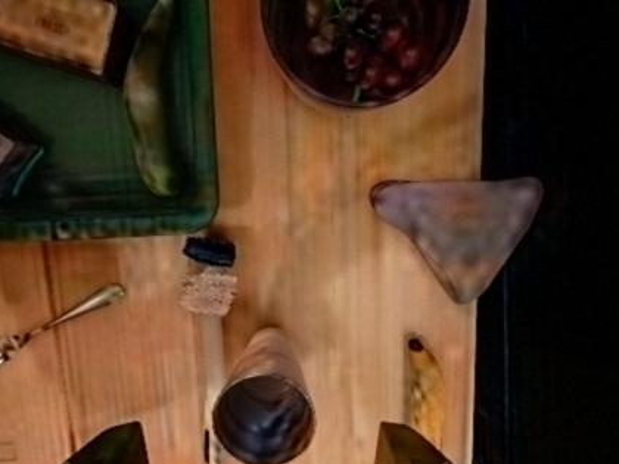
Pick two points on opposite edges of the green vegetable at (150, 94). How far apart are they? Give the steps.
True size ≈ 15.2 cm
Edge pixels: (147, 17), (155, 192)
Apparent size = sqrt((155 - 147)^2 + (192 - 17)^2) = 175 px
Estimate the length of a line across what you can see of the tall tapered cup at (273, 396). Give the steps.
True size ≈ 7.2 cm
Edge pixels: (212, 417), (307, 386)
Apparent size = sqrt((307 - 212)^2 + (417 - 386)^2) = 100 px
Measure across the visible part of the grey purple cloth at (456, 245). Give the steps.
True size ≈ 12.6 cm
Edge pixels: (455, 179), (458, 304)
Apparent size = sqrt((458 - 455)^2 + (304 - 179)^2) = 125 px
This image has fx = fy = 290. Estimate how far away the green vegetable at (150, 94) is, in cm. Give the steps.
Depth = focal length * true size / apparent size = 290 * 15.2 / 175 = 25.2 cm
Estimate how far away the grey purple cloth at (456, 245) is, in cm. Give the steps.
Depth = focal length * true size / apparent size = 290 * 12.6 / 125 = 29.2 cm
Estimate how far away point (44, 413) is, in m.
0.322
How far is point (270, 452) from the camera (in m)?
0.216
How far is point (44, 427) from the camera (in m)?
0.324
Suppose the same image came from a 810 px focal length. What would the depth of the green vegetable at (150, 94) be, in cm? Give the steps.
Depth = focal length * true size / apparent size = 810 * 15.2 / 175 = 70.4 cm
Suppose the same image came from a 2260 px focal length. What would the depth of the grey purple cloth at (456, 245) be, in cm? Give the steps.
Depth = focal length * true size / apparent size = 2260 * 12.6 / 125 = 227.8 cm
